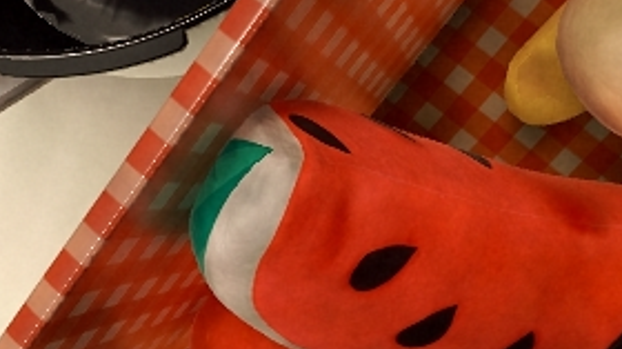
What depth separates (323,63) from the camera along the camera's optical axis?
13.1 cm

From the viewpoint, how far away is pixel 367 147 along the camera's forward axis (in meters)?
0.125

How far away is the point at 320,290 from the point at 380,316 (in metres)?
0.014

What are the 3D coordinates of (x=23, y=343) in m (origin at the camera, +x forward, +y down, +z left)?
(0.105, 0.024, 0.041)

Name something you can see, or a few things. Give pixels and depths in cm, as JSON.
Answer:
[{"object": "red watermelon plush", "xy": [365, 254], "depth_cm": 12.3}]

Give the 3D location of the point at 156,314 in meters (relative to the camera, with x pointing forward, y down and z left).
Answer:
(0.152, 0.028, 0.031)

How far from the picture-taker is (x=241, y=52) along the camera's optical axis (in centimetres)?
9.9

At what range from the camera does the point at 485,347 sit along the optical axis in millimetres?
145

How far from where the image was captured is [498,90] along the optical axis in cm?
19.0

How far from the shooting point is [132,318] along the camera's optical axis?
0.140 m

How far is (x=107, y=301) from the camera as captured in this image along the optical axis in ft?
0.397

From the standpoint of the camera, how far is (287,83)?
0.123m

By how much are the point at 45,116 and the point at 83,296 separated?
109 millimetres

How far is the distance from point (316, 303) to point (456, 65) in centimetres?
8.4
